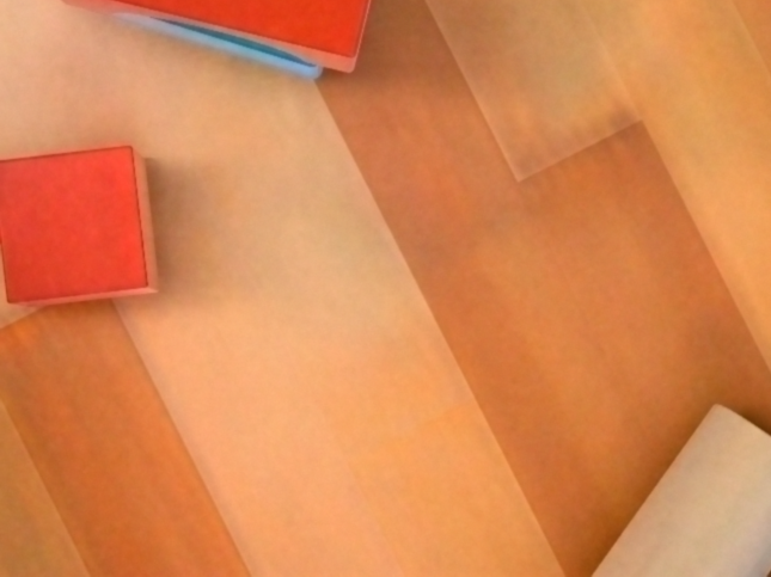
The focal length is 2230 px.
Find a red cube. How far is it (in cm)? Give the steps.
Pixel: (72, 251)
Edge pixels: (67, 153), (83, 300)
Span in pixels = √((83 - 67)² + (300 - 153)²) = 148 px
Physical span ≈ 3.1 cm
Distance from the camera = focal length · physical span / span in pixels = 2230 · 3.1 / 148 = 46.7 cm
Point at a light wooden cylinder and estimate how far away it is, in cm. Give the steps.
Pixel: (744, 488)
Edge pixels: (655, 487), (770, 570)
Span in pixels = √((770 - 655)² + (570 - 487)²) = 142 px
Physical span ≈ 2.9 cm
Distance from the camera = focal length · physical span / span in pixels = 2230 · 2.9 / 142 = 45.5 cm
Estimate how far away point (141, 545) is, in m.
0.474
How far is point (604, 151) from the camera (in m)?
0.484
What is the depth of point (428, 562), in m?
0.477
